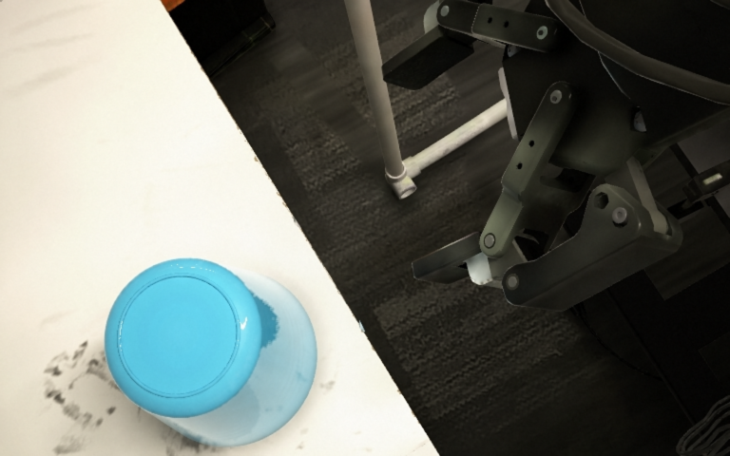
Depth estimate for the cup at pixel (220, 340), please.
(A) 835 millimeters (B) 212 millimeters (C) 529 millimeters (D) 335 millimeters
D
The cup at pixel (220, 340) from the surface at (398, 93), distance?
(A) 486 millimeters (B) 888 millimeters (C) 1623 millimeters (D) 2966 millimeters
C
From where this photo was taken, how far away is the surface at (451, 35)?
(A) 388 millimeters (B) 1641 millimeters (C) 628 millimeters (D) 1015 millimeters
A
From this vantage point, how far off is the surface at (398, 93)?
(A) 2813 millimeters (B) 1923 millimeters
B
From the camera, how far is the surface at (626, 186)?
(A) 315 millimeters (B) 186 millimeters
A
